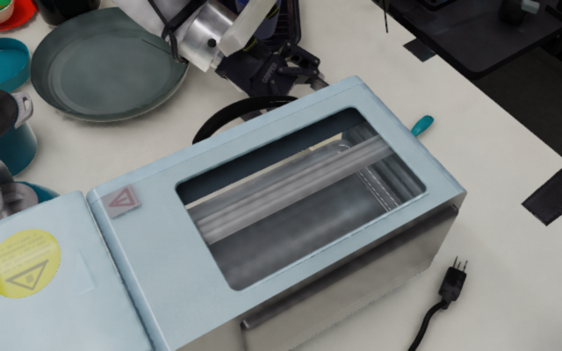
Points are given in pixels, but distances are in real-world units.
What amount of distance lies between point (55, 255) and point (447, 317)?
1.452 feet

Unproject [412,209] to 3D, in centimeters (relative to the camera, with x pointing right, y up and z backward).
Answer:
(12.0, -3.1, -49.2)

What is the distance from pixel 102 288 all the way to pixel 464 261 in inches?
17.76

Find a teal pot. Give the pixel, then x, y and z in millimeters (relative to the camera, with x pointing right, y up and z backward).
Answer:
(17,150), at (-360, 34, -731)

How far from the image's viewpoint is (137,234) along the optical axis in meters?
0.477

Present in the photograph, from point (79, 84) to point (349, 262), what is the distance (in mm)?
578

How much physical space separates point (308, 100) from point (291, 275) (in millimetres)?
203

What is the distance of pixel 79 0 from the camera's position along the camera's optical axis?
892 millimetres

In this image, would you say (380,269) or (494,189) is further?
(494,189)

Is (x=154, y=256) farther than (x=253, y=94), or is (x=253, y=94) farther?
(x=253, y=94)

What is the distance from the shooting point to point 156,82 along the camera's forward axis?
85.5 cm

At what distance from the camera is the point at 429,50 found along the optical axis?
908 mm

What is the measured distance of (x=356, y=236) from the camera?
0.476m

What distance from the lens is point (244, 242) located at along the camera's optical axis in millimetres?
575

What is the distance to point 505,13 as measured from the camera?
0.930m

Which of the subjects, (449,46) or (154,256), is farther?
(449,46)

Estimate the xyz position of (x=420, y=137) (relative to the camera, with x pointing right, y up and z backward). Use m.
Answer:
(0.207, 0.057, -0.799)

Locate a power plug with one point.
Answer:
(450, 283)

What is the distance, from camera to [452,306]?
64.7cm
